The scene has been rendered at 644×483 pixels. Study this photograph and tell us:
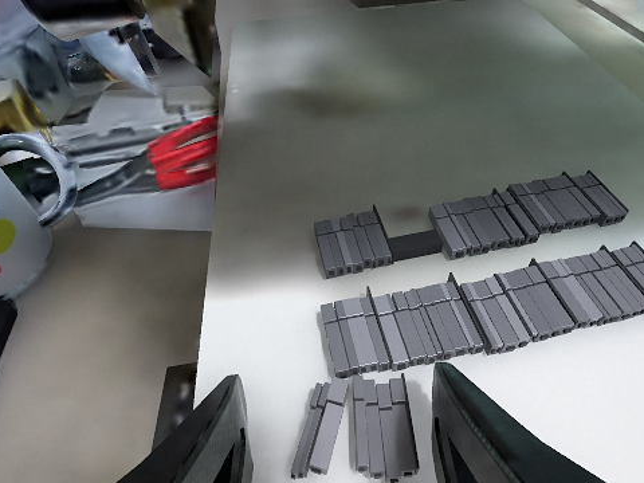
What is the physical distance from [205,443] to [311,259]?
0.084 m

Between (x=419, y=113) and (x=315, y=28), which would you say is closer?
(x=419, y=113)

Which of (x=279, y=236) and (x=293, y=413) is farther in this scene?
(x=279, y=236)

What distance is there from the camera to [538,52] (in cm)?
24.3

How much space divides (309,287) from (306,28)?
216 mm

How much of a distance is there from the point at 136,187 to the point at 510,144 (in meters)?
0.281

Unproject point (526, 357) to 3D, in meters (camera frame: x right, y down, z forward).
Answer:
(0.060, 0.034, 0.119)

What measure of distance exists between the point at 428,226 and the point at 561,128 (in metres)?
0.094

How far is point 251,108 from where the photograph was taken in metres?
0.220

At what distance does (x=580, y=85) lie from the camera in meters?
0.216

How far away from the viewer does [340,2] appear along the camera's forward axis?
323 millimetres

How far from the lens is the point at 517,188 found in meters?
0.158

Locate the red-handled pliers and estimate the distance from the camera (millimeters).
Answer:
[126,176], 350 millimeters

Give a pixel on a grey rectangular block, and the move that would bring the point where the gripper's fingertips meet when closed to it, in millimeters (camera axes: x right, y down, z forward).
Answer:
[409,468], offset (17, 17, -4)

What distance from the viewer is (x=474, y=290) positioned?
0.421 ft

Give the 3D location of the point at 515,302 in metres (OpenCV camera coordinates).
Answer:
(0.059, 0.019, 0.124)

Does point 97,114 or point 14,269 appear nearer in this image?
point 14,269

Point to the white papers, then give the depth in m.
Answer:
(176, 212), 0.324 m

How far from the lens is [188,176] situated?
332 mm

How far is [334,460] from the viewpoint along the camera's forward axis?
10.5cm
